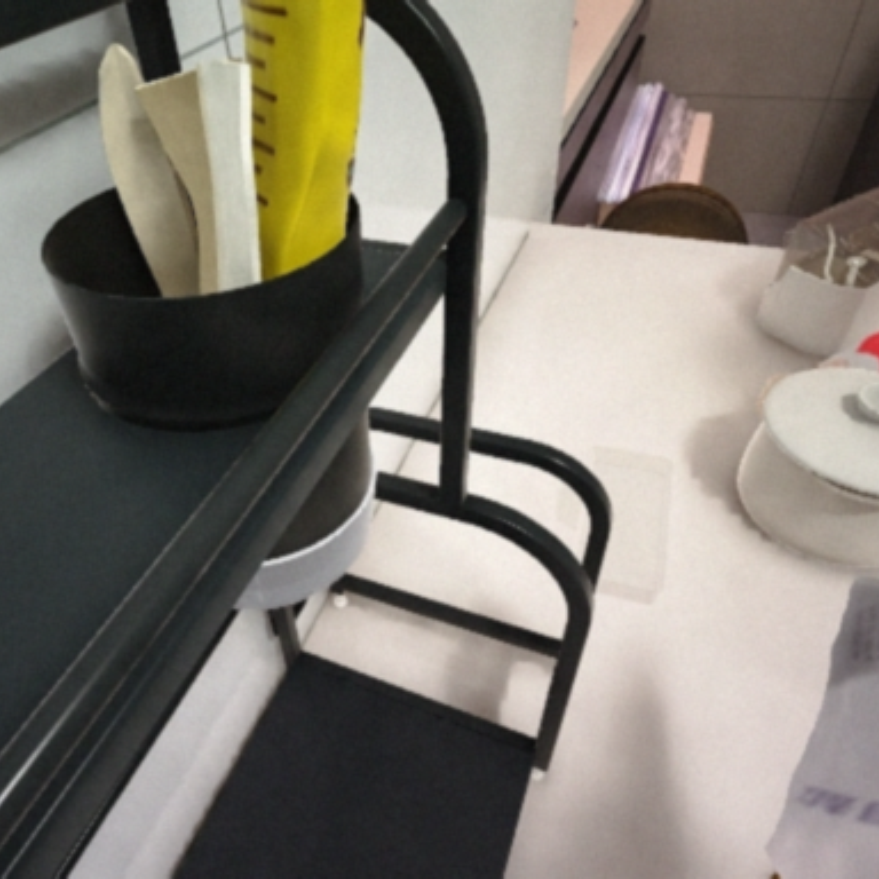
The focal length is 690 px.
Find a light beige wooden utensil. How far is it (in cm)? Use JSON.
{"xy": [159, 227], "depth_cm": 20.1}
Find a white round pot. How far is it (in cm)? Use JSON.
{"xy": [811, 504], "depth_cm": 49.5}
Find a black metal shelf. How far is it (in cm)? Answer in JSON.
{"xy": [46, 520], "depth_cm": 15.2}
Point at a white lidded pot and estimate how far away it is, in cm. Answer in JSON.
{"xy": [873, 442], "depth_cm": 47.2}
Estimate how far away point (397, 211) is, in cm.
49.1
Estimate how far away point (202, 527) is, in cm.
12.0
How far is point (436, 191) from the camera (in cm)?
55.8
